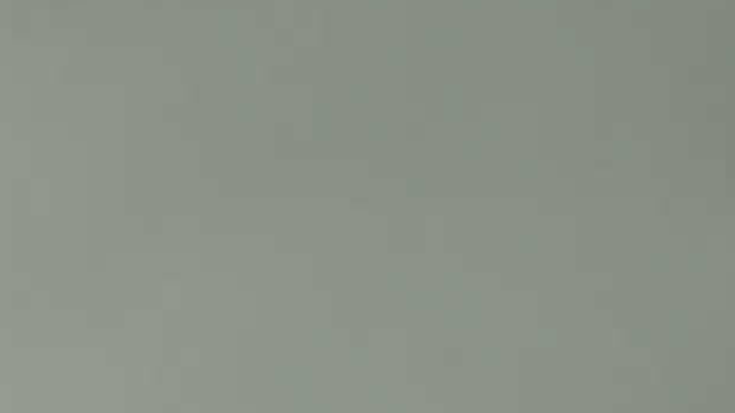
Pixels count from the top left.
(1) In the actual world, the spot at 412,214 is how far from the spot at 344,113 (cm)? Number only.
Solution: 4.5
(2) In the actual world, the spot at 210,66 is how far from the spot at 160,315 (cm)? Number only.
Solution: 8.3
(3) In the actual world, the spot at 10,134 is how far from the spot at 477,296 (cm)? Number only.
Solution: 18.2
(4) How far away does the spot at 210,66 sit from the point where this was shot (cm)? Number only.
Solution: 52.4
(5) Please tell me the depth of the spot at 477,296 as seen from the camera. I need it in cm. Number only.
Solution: 43.3
